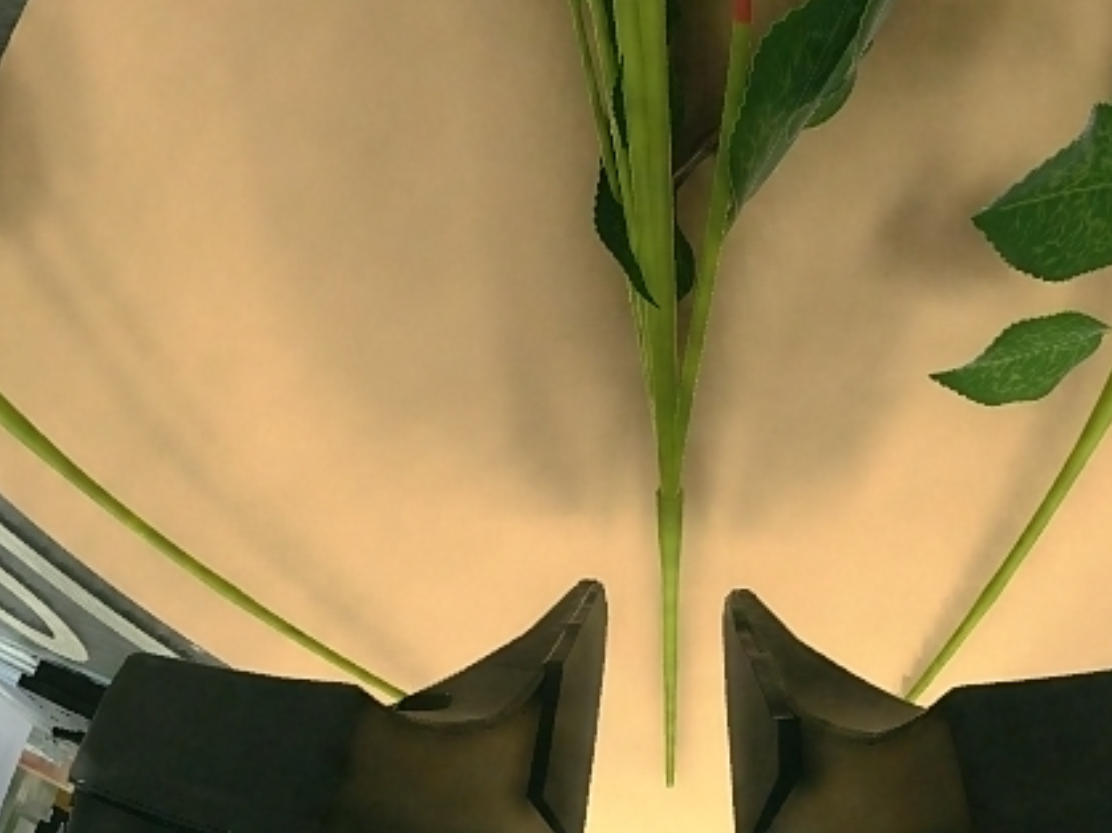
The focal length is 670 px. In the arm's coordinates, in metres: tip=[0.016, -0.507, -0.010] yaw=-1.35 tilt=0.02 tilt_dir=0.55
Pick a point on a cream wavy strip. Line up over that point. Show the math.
Cream wavy strip: pixel (59, 645)
Where the gripper would land: (664, 536)
Offset right in the image ~ -0.354 m
Offset up in the image ~ -0.152 m
Image right, in the arm's axes = (cos(yaw), sin(yaw)) = (cos(-1.35), sin(-1.35)) = (0.219, -0.976)
Image up, in the arm's axes = (-sin(yaw), cos(yaw)) = (0.976, 0.219)
Move = offset right * image right + offset up * image up = -0.354 * (0.219, -0.976) + (-0.152) * (0.976, 0.219) = (-0.226, 0.312) m
Target = tip + move = (0.016, -0.507) + (-0.226, 0.312) = (-0.210, -0.195) m
Distance to move = sqrt((-0.226)**2 + 0.312**2) = 0.385 m
Lined up before moving (within 0.02 m)? 0.385 >= 0.02, so no
